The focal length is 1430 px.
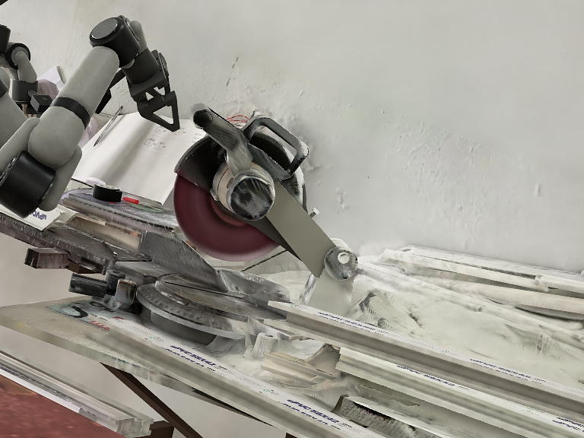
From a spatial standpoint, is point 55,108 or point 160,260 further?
point 160,260

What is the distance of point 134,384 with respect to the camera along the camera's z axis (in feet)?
9.468

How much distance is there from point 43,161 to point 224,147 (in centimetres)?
52.5

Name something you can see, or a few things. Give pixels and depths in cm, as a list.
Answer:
- dusty profile (440,255): 288.6 cm
- white profile (571,406): 231.3 cm
- grey catalogue (118,217): 302.6 cm
- miter saw (245,182): 254.4 cm

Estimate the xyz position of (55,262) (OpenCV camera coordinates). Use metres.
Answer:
(-0.475, 0.088, 2.868)

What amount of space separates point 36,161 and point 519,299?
1047 millimetres

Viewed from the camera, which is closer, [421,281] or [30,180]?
[30,180]

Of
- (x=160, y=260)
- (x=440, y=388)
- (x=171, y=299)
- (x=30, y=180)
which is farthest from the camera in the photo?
(x=160, y=260)

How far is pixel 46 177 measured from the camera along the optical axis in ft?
6.884

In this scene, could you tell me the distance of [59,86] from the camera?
3.529 meters

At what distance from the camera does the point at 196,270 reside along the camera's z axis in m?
2.860

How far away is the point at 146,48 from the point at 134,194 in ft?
2.782

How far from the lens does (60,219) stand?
296.3cm

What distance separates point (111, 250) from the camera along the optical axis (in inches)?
114.15

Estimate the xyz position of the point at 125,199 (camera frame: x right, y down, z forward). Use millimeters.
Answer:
(-368, -43, 3161)

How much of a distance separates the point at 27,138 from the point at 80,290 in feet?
2.233

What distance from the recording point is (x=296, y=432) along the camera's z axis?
88.66 inches

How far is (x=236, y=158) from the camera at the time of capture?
8.452 ft
